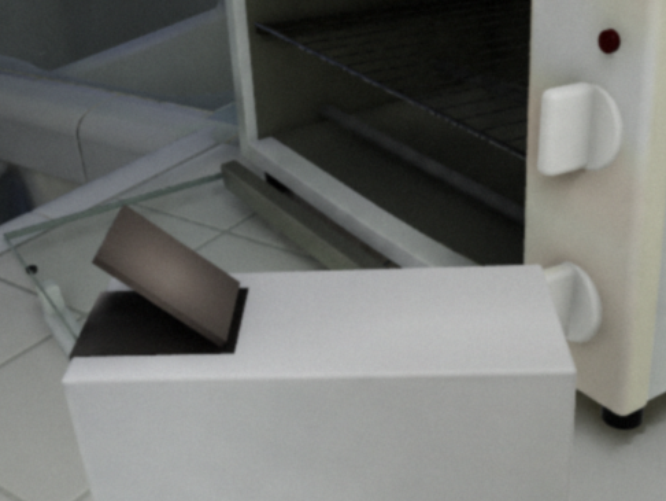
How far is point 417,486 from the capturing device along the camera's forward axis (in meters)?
0.187

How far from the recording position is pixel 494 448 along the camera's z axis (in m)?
0.180

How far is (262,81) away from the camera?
2.032 ft

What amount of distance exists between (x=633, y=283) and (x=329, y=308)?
18.9 centimetres

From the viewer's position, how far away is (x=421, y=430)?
0.590 ft

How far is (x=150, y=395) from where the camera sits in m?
0.181

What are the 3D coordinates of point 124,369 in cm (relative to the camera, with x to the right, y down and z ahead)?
(-3.9, 2.3, 18.2)

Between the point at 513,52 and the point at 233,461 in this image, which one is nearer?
the point at 233,461

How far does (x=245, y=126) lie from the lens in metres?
0.628

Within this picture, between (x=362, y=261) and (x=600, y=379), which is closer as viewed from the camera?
(x=600, y=379)

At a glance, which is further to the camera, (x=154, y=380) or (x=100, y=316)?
(x=100, y=316)

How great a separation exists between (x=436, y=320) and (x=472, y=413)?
21 mm

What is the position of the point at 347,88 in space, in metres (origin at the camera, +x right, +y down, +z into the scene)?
(0.010, -0.111, 0.657)

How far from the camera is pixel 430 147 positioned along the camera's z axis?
60.1cm

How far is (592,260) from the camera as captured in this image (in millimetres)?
362

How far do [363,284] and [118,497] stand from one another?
66mm

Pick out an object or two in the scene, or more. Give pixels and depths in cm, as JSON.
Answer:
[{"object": "oven wire rack", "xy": [395, 92], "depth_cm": 48.1}]

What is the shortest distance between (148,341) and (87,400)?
0.016 metres
